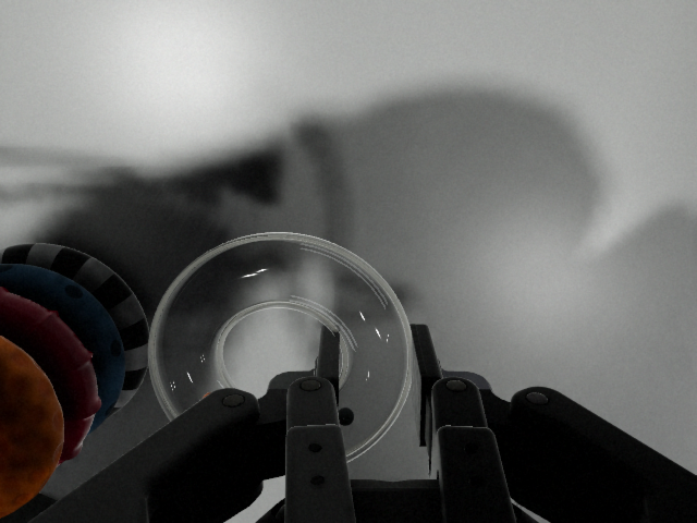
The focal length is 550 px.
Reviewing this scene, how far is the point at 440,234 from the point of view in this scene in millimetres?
299

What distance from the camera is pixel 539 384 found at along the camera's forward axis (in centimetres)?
32.5

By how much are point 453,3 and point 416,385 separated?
0.20 meters

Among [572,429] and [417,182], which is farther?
[417,182]

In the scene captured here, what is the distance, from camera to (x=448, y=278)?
305 mm

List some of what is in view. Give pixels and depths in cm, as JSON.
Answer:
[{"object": "transparent ring", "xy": [285, 280], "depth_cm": 15.6}]

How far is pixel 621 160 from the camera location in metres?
0.29

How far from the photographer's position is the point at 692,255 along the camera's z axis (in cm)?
30.6

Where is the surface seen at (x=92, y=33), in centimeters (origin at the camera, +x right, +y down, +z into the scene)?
(-12.4, -11.1, 26.6)

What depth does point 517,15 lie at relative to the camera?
0.27m

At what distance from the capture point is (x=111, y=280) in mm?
283

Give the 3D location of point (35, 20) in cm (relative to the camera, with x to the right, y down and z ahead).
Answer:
(-15.1, -11.6, 26.4)

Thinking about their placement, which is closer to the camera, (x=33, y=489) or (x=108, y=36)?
(x=33, y=489)

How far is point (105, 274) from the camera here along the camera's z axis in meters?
0.28

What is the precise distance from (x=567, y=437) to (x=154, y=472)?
0.286 ft

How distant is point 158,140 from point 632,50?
244mm

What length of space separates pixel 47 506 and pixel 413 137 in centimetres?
175.4

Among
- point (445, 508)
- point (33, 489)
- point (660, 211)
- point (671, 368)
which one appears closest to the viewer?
point (445, 508)
